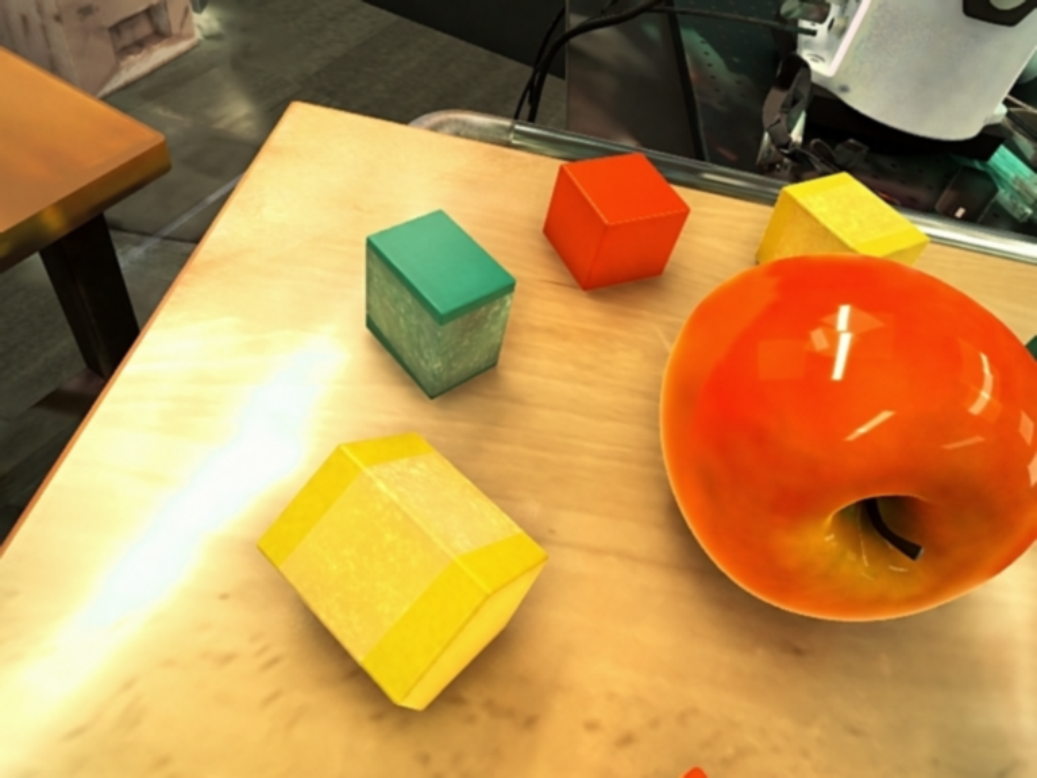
The physical width of the red block at (602, 224) comes out to 4.9 cm.
Looking through the camera, the red block at (602, 224) is about 20.9 cm away.
